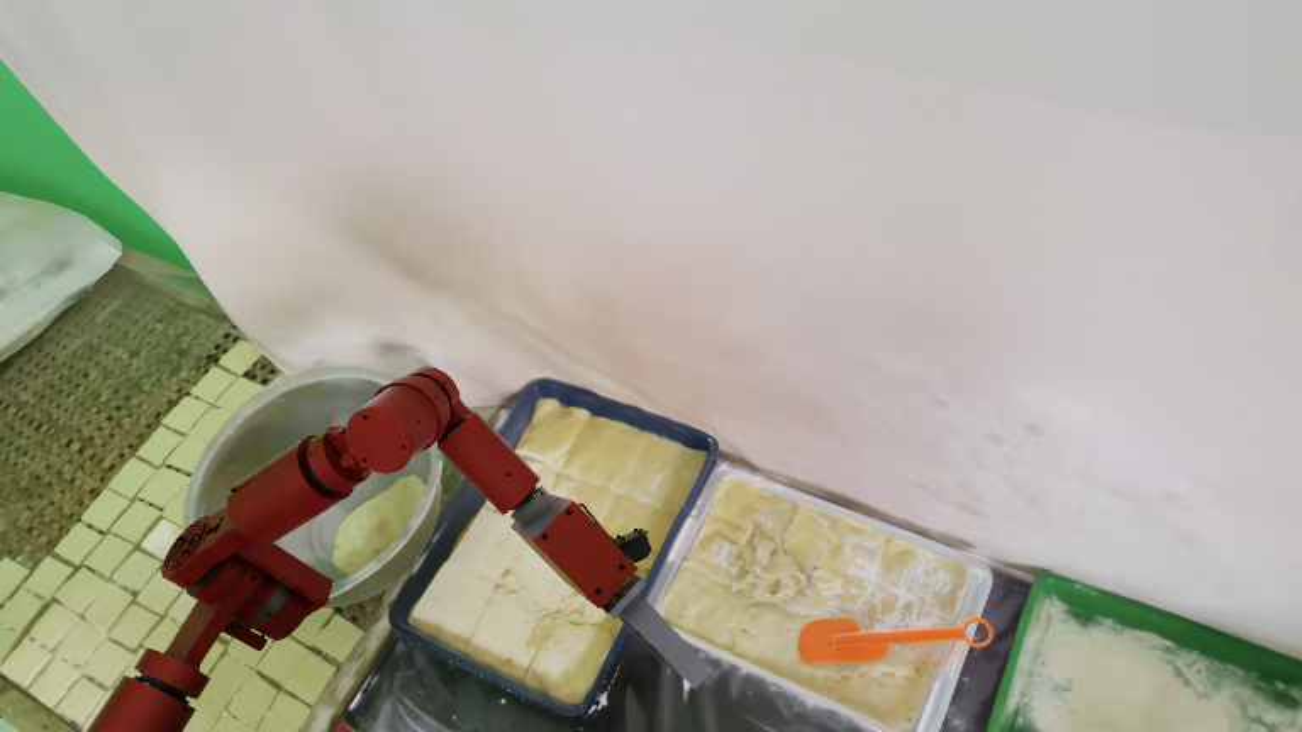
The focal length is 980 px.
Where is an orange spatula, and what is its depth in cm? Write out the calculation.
Location: (814, 637)
Opposite edges: (798, 641), (993, 639)
Span in pixels = √((993 − 798)² + (641 − 639)²) = 195 px
Real span ≈ 18.3 cm
Depth = focal length × real span ÷ span in pixels = 980 × 18.3 ÷ 195 = 92.0 cm
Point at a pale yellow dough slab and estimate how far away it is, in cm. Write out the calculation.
Location: (704, 602)
Opposite edges: (688, 554), (944, 652)
Span in pixels = √((944 − 688)² + (652 − 554)²) = 274 px
Real span ≈ 27.3 cm
Depth = focal length × real span ÷ span in pixels = 980 × 27.3 ÷ 274 = 97.6 cm
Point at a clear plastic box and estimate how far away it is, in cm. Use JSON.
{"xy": [948, 553], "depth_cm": 98.4}
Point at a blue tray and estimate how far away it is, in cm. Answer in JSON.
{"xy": [422, 576], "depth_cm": 108.5}
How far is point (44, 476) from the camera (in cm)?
130.3
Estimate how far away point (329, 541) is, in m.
1.158
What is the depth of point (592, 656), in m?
1.012
